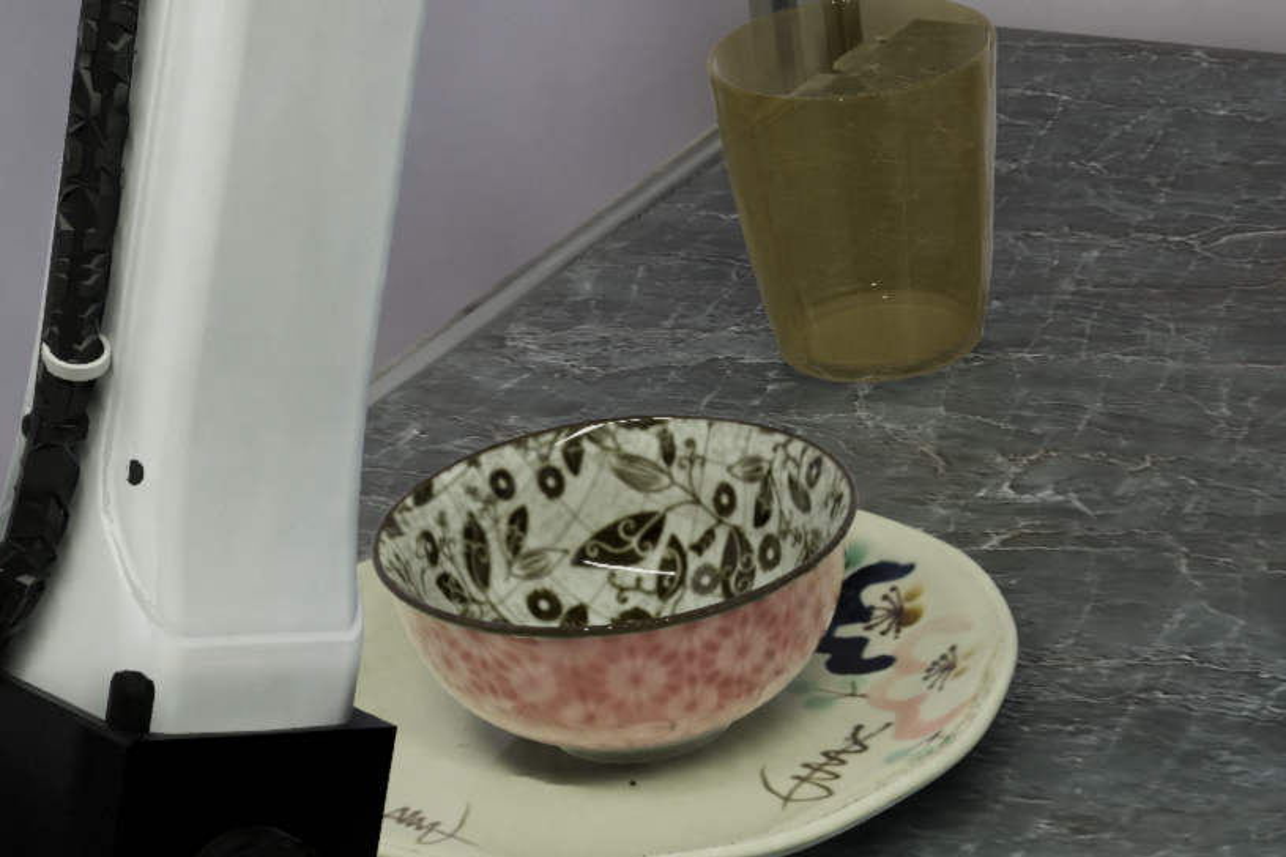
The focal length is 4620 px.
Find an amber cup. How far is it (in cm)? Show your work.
Location: (867, 208)
Edge pixels: (733, 191), (992, 191)
Size in pixels = 992 - 733 = 259 px
True size ≈ 7.4 cm
Depth = focal length · true size / size in pixels = 4620 · 7.4 / 259 = 132.0 cm
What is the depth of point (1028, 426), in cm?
129.1
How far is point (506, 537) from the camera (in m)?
1.16
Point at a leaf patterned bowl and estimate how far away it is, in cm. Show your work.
Location: (500, 593)
Edge pixels: (387, 589), (839, 589)
Size in pixels = 839 - 387 = 452 px
True size ≈ 10.7 cm
Depth = focal length · true size / size in pixels = 4620 · 10.7 / 452 = 109.4 cm
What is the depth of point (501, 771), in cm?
112.4
